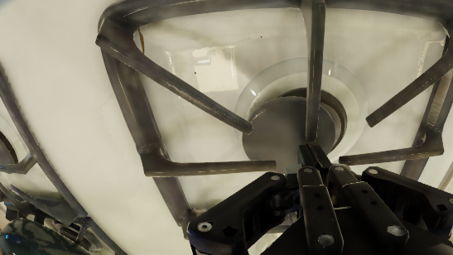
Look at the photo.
### how much to move the arm left or right and up or down so it lines up with the spot at <67, 240>
30.8 cm to the left and 15.0 cm down

### Estimate the vertical offset, in the gripper's frame, from the end-effector axis to the spot at <109, 180>.
4.4 cm down

### In the wrist cam view, is the spot at <199, 136> up or down from where the gripper points, and by how much?
0.5 cm up

### How far does the hand need to go straight ahead to be even with the spot at <109, 180>?
About 3.0 cm

### In this picture, the spot at <109, 180> is left of the gripper or right?
Left

### Relative to the gripper, how far over to the left or right is the spot at <199, 136>?
8.6 cm to the left

